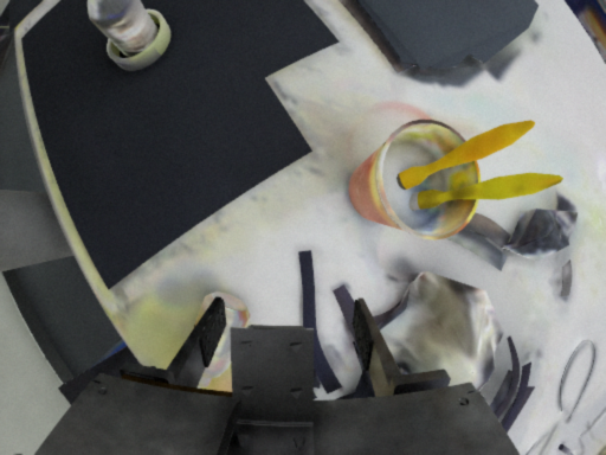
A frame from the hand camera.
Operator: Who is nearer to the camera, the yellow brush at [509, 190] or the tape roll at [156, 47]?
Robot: yellow brush
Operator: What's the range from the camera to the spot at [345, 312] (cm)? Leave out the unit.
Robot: 39
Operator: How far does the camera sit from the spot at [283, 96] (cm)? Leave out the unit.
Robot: 37
